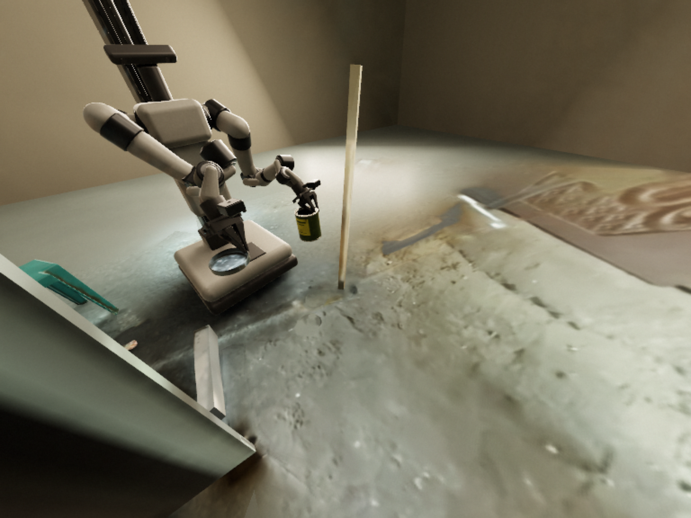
Operator: how far apart the open green tin at (310, 223) and the small round lid at (223, 259)
Tell me briefly.
Robot: It's about 17.5 inches.
Operator: how far apart the long wooden strip at (349, 164) and pixel (196, 128)
Tell me briefly.
Robot: It's about 22.4 inches.
Operator: how far apart pixel (120, 61) and pixel (237, 117)
Tell me briefly.
Robot: It's about 12.8 inches.
